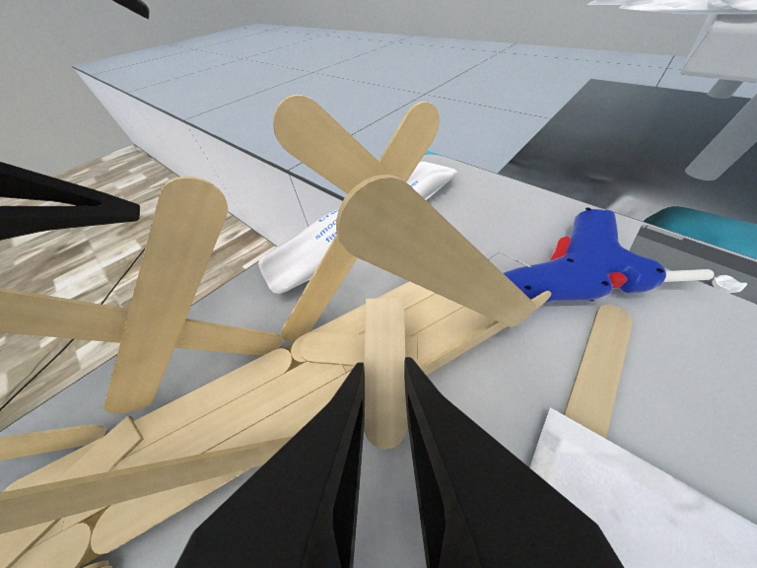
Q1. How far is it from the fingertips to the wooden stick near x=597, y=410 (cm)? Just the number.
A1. 12.0

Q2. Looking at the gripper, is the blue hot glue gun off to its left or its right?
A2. right

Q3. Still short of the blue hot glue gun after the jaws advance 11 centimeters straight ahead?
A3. no

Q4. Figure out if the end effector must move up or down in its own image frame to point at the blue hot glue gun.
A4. up

